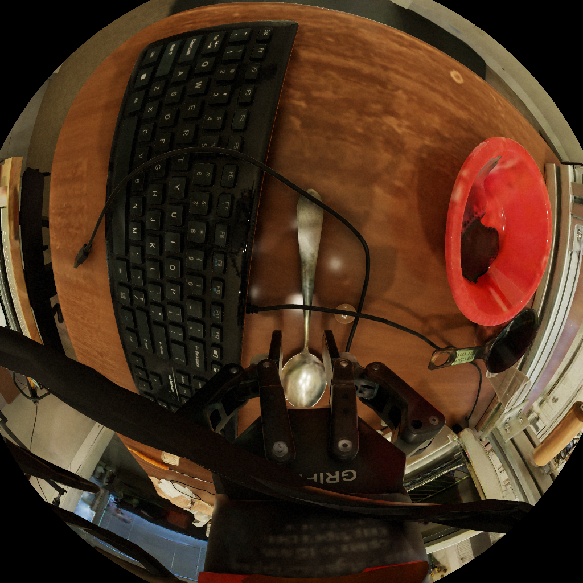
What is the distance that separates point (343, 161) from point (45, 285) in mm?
667

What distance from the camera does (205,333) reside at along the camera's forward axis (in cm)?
16.7

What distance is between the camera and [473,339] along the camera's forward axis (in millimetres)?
192

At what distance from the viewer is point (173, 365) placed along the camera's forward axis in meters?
0.186

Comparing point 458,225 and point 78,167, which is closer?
point 458,225

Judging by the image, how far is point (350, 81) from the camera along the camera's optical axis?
109 mm

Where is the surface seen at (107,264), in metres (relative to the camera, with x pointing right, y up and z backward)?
(-0.168, 0.025, -0.154)

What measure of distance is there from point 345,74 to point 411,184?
3.96 inches

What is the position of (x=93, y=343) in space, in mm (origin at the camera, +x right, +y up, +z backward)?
(-261, -68, -207)

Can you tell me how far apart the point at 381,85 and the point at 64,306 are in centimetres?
42.0

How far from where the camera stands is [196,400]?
0.095 meters

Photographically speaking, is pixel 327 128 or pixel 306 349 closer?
pixel 327 128

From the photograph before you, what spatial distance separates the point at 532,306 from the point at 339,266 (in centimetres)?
29.3

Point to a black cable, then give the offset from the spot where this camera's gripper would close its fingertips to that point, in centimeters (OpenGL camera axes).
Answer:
(83, 255), offset (-21.1, 7.3, 2.4)

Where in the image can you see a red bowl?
(506, 192)

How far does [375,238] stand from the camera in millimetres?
156

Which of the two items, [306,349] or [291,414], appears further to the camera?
[306,349]

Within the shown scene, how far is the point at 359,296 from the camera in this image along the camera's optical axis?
0.573 feet

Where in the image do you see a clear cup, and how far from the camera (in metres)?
[519, 383], 0.151 metres

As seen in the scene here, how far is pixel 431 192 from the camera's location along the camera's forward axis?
0.139m
